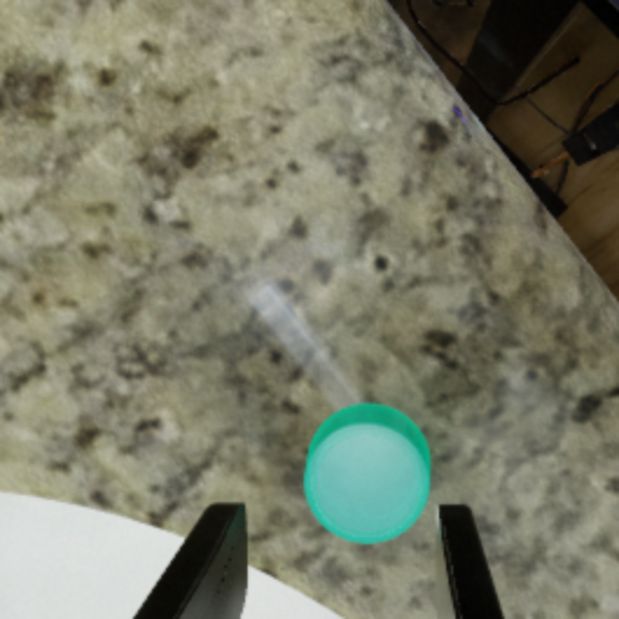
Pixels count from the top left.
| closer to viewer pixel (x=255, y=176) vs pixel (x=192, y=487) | pixel (x=255, y=176) |
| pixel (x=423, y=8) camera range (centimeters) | 77.3 |
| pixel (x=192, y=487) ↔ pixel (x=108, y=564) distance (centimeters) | 25.2 |
